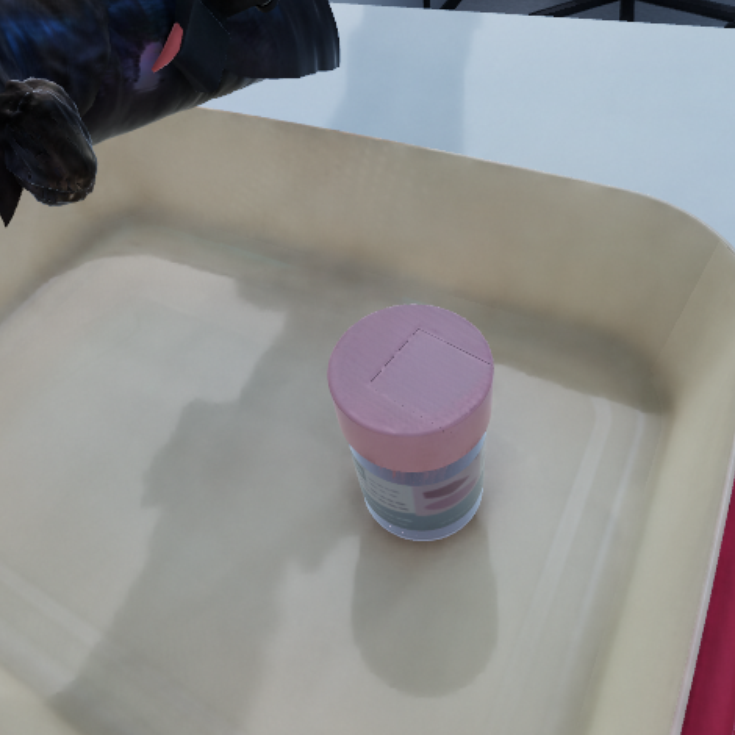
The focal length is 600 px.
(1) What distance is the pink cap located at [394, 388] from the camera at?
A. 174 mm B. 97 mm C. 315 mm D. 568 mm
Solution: A
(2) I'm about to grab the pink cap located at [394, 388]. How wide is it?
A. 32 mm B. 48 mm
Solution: B
